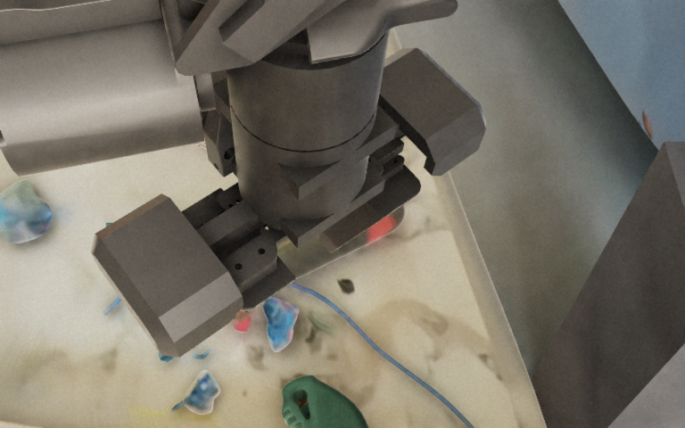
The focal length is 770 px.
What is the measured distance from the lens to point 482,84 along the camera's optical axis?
124.4 cm

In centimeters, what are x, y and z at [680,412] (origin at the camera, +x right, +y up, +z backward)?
(29.2, -17.2, -66.3)

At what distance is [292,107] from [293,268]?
26.9 cm

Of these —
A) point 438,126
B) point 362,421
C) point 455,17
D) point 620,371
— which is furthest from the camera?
point 455,17

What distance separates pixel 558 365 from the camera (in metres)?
0.851

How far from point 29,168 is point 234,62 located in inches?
3.08

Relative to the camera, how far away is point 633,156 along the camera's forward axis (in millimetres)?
1163

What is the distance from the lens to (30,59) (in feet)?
0.731

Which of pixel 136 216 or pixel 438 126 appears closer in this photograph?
pixel 136 216

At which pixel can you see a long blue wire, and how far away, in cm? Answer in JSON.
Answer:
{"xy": [421, 383], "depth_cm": 49.2}

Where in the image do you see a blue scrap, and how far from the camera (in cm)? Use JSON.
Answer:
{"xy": [276, 333], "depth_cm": 50.2}

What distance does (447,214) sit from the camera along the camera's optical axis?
22.38 inches

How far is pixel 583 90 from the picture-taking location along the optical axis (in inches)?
48.69

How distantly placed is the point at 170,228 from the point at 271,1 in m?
0.152

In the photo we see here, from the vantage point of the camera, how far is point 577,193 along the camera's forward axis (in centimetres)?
112.4

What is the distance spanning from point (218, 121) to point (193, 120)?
7.2 centimetres

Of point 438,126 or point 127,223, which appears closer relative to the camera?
point 127,223

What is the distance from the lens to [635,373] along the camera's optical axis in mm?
631

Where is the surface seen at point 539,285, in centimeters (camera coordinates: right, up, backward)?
(26.7, -9.7, -104.0)
